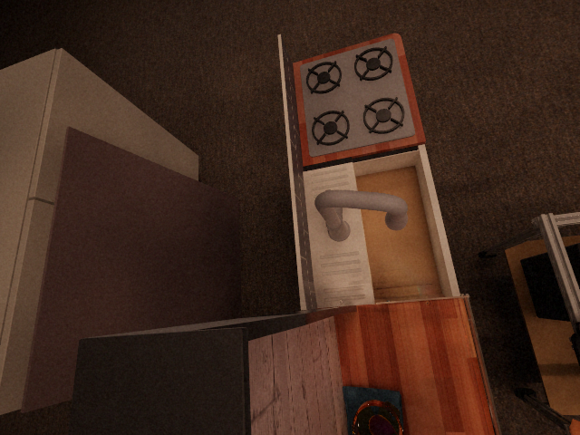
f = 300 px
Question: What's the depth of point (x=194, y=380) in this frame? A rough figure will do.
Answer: 12 centimeters or so.

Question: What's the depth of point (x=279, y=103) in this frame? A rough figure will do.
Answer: 144 centimeters or so.

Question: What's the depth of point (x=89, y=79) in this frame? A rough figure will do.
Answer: 90 centimeters or so.

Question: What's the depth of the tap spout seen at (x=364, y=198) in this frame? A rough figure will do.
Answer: 41 centimeters or so.

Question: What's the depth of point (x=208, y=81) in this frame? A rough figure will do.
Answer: 162 centimeters or so.

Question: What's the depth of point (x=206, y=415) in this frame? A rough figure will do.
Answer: 12 centimeters or so.

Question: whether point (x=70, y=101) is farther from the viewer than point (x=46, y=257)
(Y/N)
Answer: Y

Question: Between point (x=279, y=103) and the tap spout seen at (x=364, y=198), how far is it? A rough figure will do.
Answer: Close to 117 centimeters.

